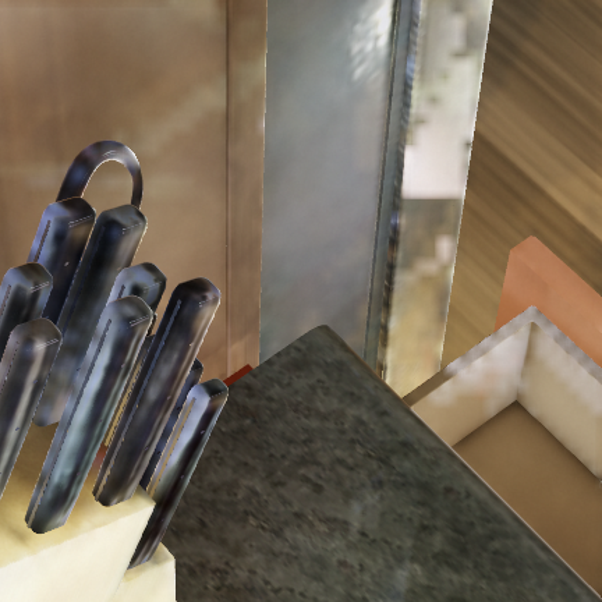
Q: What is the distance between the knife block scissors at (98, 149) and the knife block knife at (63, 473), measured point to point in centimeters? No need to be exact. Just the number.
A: 13
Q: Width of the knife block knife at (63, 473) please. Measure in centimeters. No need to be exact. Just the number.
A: 2
